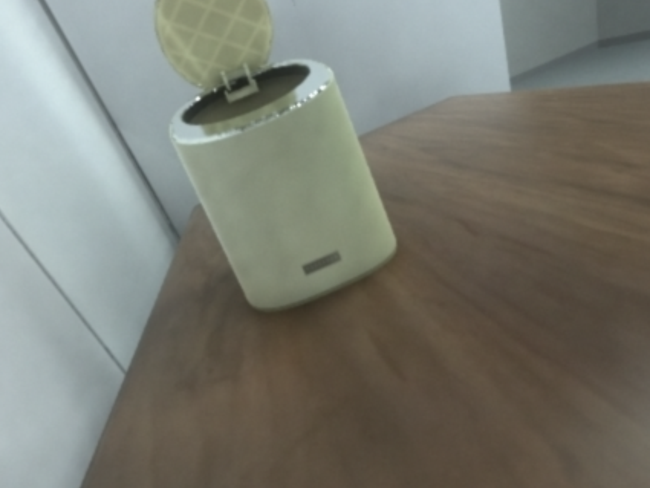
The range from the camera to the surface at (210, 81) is 28.8cm.
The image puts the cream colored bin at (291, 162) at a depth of 19.5cm.
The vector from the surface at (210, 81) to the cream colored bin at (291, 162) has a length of 16.3cm.
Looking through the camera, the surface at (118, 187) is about 48.8cm away.
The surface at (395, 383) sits 16.4cm from the camera.
